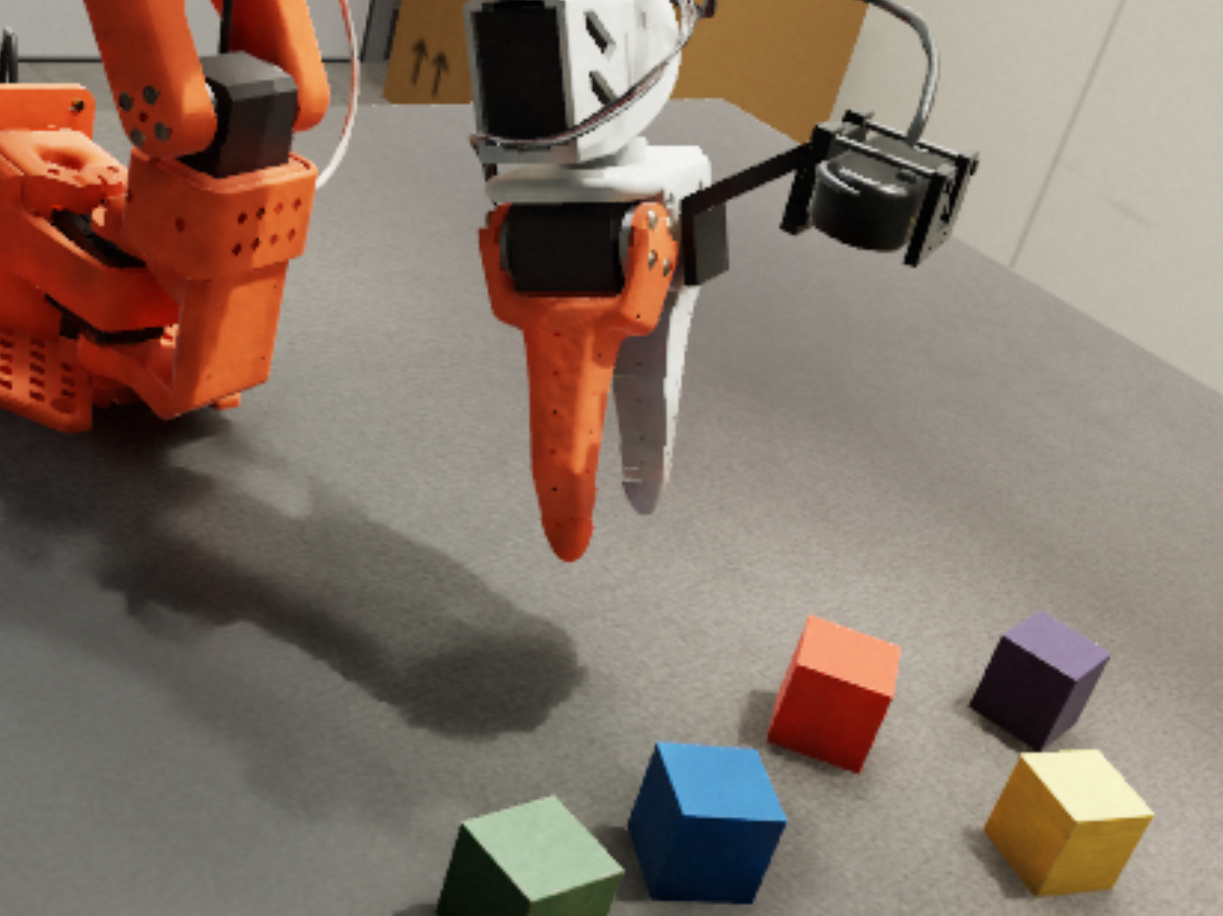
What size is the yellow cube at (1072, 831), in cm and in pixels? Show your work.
True size ≈ 4.6 cm
Edges: (1014, 766), (1116, 880)
Size in pixels = sqrt((1116 - 1014)^2 + (880 - 766)^2) = 153 px
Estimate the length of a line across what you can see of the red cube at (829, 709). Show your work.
True size ≈ 4.0 cm
Edges: (813, 758), (856, 634)
Size in pixels = sqrt((856 - 813)^2 + (758 - 634)^2) = 131 px
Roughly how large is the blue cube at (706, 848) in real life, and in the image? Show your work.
True size ≈ 4.1 cm
Edges: (703, 904), (712, 746)
Size in pixels = sqrt((712 - 703)^2 + (904 - 746)^2) = 158 px
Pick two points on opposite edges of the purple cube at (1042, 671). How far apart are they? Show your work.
True size ≈ 4.0 cm
Edges: (1007, 730), (1070, 627)
Size in pixels = sqrt((1070 - 1007)^2 + (730 - 627)^2) = 121 px
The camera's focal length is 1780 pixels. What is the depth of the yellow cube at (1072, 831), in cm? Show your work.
Distance from the camera = focal length * true size / size in pixels = 1780 * 4.6 / 153 = 53.5 cm
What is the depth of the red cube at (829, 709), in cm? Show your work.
Distance from the camera = focal length * true size / size in pixels = 1780 * 4.0 / 131 = 54.4 cm
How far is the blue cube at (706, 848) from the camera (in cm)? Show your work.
Distance from the camera = focal length * true size / size in pixels = 1780 * 4.1 / 158 = 46.2 cm
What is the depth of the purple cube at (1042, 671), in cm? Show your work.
Distance from the camera = focal length * true size / size in pixels = 1780 * 4.0 / 121 = 58.8 cm
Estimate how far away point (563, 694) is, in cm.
52.2
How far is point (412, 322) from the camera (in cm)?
69.3
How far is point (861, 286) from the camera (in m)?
0.874
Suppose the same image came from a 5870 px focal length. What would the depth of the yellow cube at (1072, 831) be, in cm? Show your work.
Distance from the camera = focal length * true size / size in pixels = 5870 * 4.6 / 153 = 176.5 cm
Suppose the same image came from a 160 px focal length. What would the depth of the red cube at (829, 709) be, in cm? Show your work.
Distance from the camera = focal length * true size / size in pixels = 160 * 4.0 / 131 = 4.9 cm
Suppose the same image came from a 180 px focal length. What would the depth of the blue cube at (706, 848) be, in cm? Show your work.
Distance from the camera = focal length * true size / size in pixels = 180 * 4.1 / 158 = 4.7 cm
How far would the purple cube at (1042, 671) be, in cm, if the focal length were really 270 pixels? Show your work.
Distance from the camera = focal length * true size / size in pixels = 270 * 4.0 / 121 = 8.9 cm
